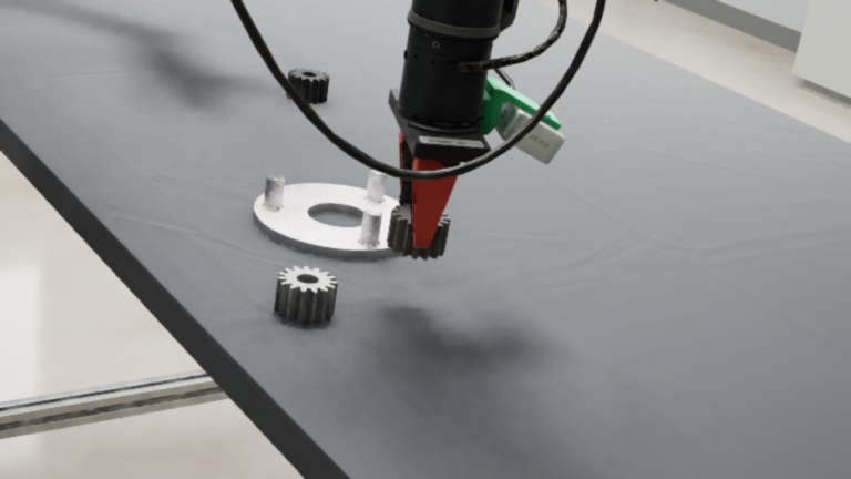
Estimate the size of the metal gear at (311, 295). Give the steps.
Actual size ≈ 4.2 cm
Endpoints: (275, 291), (335, 299)
Apparent size = √((335 − 275)² + (299 − 291)²) = 61 px
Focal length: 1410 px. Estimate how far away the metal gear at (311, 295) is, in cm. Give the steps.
Depth = focal length × actual size ÷ apparent size = 1410 × 4.2 ÷ 61 = 97.1 cm
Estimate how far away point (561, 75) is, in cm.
166.8
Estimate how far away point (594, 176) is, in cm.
134.8
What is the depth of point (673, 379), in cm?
97.5
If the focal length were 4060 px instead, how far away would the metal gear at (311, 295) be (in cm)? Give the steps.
Depth = focal length × actual size ÷ apparent size = 4060 × 4.2 ÷ 61 = 279.5 cm
